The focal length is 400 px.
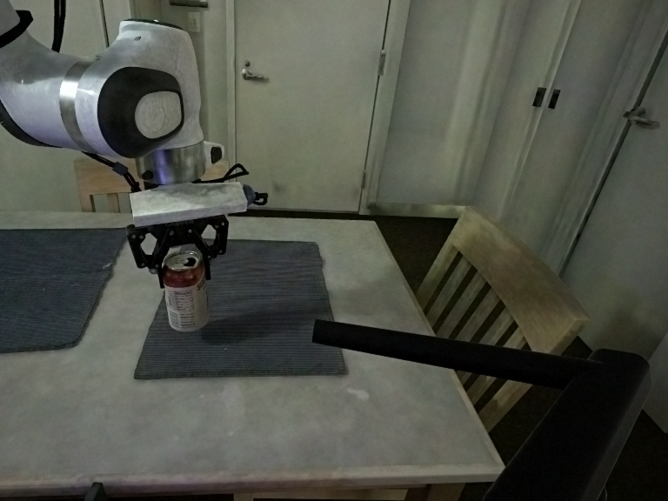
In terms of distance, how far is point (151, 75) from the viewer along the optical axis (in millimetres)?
390

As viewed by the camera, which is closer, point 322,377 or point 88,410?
point 88,410

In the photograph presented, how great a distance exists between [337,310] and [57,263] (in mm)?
600

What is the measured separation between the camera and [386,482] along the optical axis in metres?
0.52

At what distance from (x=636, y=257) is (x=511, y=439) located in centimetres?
92.2

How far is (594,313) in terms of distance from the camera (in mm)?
1963

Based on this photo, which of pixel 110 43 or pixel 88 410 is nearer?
pixel 88 410

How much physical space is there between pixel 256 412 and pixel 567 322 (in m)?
0.48

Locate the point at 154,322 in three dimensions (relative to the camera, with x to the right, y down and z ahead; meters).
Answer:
(-0.321, 0.128, 0.697)

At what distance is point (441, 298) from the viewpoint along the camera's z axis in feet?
3.33

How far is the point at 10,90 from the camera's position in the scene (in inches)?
14.48

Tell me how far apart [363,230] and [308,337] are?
0.48 metres

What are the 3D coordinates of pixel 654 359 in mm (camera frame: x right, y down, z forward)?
(1222, 420, 1663)

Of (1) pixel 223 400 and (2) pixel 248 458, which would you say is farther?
(1) pixel 223 400

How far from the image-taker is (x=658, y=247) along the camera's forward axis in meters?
1.67

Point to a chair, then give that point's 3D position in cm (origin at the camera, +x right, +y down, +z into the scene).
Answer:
(517,274), at (34.4, 4.6, 79.9)

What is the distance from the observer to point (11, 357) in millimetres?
590

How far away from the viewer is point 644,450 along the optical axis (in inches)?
60.20
